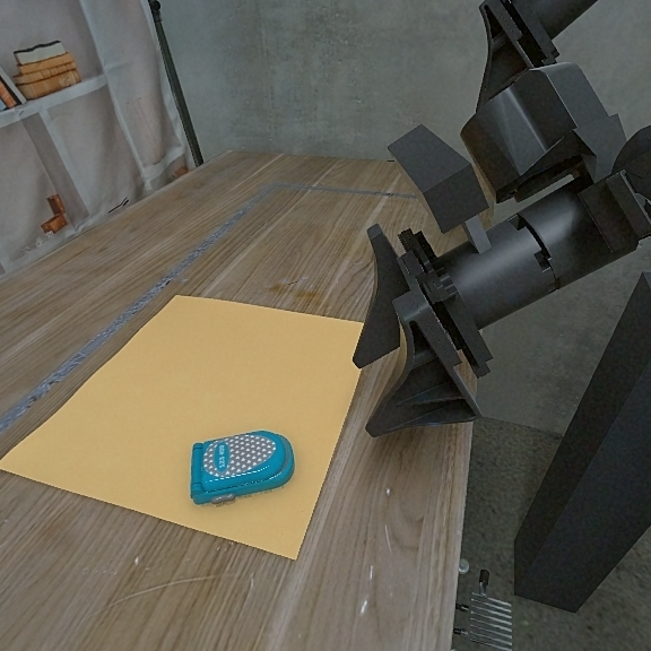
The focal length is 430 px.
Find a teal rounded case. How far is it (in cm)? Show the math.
Pixel: (255, 463)
Endpoints: (191, 476), (293, 456)
Apparent span = sqrt((293 - 191)^2 + (476 - 456)^2) = 104 px
Physical span ≈ 8.9 cm
Distance = focal length * physical span / apparent span = 430 * 8.9 / 104 = 36.8 cm
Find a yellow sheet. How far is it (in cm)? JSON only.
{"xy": [262, 374], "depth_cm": 49.2}
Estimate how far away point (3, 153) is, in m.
0.663
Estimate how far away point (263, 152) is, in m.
1.190
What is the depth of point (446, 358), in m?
0.242
